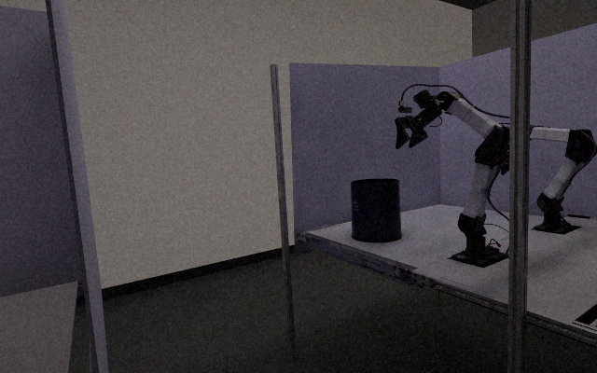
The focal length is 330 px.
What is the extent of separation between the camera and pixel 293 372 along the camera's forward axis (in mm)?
1789

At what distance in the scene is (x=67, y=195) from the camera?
1213mm

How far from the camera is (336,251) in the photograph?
1486mm

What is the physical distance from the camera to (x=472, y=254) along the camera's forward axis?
3.927 feet

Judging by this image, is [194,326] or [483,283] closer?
[483,283]

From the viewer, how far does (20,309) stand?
3.266 feet

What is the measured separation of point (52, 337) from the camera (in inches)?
32.35

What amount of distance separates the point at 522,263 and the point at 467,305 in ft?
6.203

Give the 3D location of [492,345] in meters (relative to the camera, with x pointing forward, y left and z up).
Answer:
(1.921, -1.124, -0.919)

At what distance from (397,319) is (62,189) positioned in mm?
2071

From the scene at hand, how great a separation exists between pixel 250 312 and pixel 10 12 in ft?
7.034

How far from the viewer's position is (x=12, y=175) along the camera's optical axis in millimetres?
1128

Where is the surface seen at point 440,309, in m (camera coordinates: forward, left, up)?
(2.377, -1.017, -0.877)

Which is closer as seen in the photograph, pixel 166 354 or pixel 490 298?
pixel 490 298

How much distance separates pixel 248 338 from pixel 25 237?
1423 millimetres

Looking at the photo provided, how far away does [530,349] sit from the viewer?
6.128ft

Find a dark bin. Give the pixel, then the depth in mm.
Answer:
(372,215), 1455 mm

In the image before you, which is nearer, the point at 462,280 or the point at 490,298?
the point at 490,298
